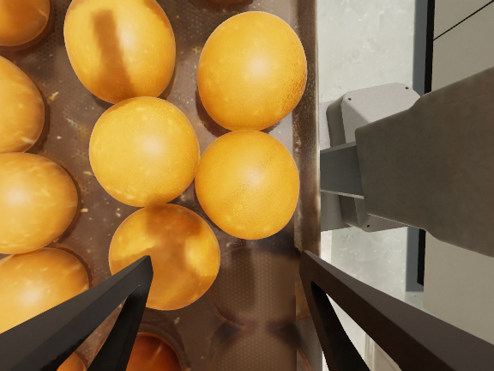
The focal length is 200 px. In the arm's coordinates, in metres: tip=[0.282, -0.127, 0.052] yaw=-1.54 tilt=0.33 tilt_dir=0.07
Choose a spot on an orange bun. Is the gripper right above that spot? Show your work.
Orange bun: pixel (9, 212)
Going straight down, the gripper lands at: (226, 229)
Gap right in the picture ~ -0.180 m
Gap up in the picture ~ 0.019 m
Picture right, in the arm's axes = (cos(yaw), sin(yaw)) = (cos(-1.54), sin(-1.54)) = (0.031, -1.000)
Picture up, in the arm's axes = (-sin(yaw), cos(yaw)) = (1.000, 0.031)
Move = gap right * picture right + gap up * picture up = -0.180 * (0.031, -1.000) + 0.019 * (1.000, 0.031) = (0.013, 0.181) m
Target = tip + move = (0.282, -0.127) + (0.013, 0.181) = (0.295, 0.054) m
Length of the move = sqrt(0.013**2 + 0.181**2) = 0.181 m
Lined up (within 0.02 m)? 0.181 >= 0.02, so no
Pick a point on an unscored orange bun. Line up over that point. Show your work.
Unscored orange bun: pixel (236, 174)
Going straight down, the gripper lands at: (226, 229)
Gap right in the picture ~ 0.008 m
Gap up in the picture ~ 0.048 m
Picture right, in the arm's axes = (cos(yaw), sin(yaw)) = (cos(-1.54), sin(-1.54)) = (0.031, -1.000)
Picture up, in the arm's axes = (-sin(yaw), cos(yaw)) = (1.000, 0.031)
Move = gap right * picture right + gap up * picture up = 0.008 * (0.031, -1.000) + 0.048 * (1.000, 0.031) = (0.048, -0.007) m
Target = tip + move = (0.282, -0.127) + (0.048, -0.007) = (0.330, -0.134) m
Length of the move = sqrt(0.048**2 + (-0.007)**2) = 0.049 m
Lined up before the move (within 0.02 m)? 0.049 >= 0.02, so no
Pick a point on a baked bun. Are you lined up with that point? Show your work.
Baked bun: pixel (137, 153)
Going straight down, the gripper lands at: (226, 229)
Gap right in the picture ~ -0.068 m
Gap up in the picture ~ 0.065 m
Picture right, in the arm's axes = (cos(yaw), sin(yaw)) = (cos(-1.54), sin(-1.54)) = (0.031, -1.000)
Picture up, in the arm's axes = (-sin(yaw), cos(yaw)) = (1.000, 0.031)
Move = gap right * picture right + gap up * picture up = -0.068 * (0.031, -1.000) + 0.065 * (1.000, 0.031) = (0.063, 0.070) m
Target = tip + move = (0.282, -0.127) + (0.063, 0.070) = (0.345, -0.057) m
Length of the move = sqrt(0.063**2 + 0.070**2) = 0.094 m
Lined up (within 0.02 m)? 0.094 >= 0.02, so no
